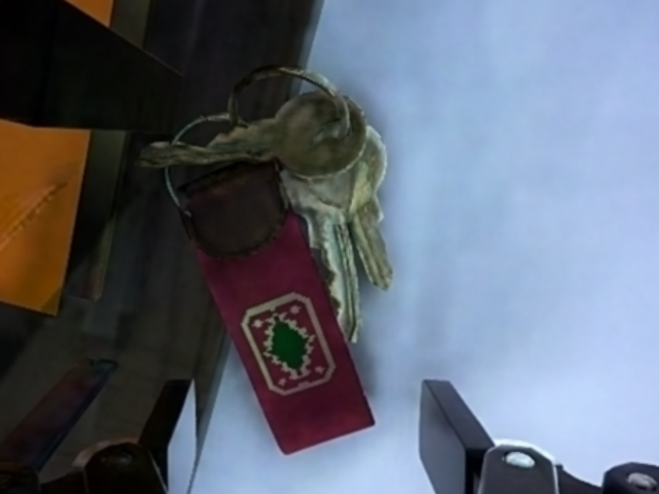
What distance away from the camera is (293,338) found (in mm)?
155

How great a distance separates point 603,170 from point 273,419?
0.372 ft

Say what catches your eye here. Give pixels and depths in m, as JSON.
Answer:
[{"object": "small red key fob", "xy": [301, 323], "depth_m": 0.155}]

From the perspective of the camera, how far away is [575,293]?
170 mm

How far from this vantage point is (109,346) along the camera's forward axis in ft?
2.97

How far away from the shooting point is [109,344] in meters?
0.90

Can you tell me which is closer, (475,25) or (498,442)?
(498,442)

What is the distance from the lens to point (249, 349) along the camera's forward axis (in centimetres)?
15.5

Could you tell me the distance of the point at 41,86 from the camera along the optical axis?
0.34 m

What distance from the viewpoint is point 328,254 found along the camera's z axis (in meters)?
0.15

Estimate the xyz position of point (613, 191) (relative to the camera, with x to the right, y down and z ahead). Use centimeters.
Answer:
(7.8, -1.5, 16.6)

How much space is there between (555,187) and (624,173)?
1.9 centimetres

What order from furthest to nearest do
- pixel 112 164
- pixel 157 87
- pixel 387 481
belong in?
pixel 112 164, pixel 157 87, pixel 387 481

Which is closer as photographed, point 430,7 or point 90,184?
point 430,7

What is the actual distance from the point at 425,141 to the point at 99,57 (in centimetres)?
34.9

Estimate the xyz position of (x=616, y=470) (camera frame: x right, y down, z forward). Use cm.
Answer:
(5.0, 3.9, 10.5)

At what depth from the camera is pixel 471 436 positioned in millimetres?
119

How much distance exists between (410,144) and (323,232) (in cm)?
3.4
